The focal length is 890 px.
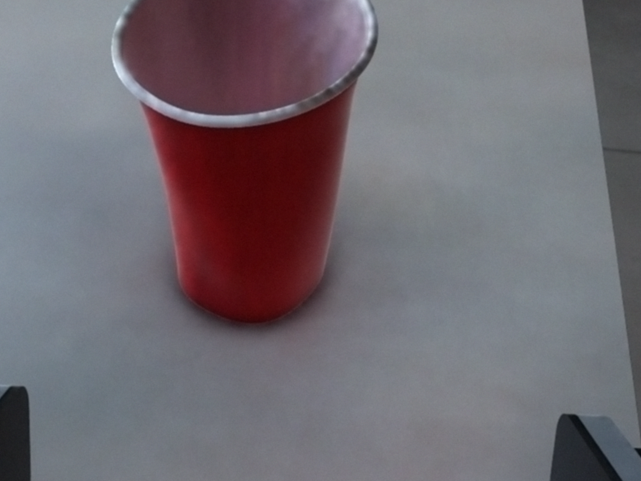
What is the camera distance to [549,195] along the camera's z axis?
0.434 m

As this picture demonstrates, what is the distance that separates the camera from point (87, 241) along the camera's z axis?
0.401 meters

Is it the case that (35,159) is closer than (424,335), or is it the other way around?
(424,335)

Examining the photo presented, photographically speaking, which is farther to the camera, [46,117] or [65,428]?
[46,117]

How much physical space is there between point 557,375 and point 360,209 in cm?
12.1

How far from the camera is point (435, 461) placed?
1.064 ft

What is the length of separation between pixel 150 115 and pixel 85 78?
212 mm

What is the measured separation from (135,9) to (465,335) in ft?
0.597

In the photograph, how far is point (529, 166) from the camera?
0.449m

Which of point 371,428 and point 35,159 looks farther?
point 35,159

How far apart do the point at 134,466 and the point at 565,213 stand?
0.230 metres

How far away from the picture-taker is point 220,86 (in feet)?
1.211

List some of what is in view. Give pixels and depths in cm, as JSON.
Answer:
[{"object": "red cup", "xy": [263, 167], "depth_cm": 30.1}]

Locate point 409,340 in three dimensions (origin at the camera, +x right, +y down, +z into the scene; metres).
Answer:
(0.036, 0.041, 0.365)

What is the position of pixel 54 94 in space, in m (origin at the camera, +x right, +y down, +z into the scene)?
(-0.145, -0.079, 0.483)

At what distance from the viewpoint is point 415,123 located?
0.473 m

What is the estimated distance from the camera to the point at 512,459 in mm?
326

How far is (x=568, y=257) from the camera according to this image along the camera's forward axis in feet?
1.323
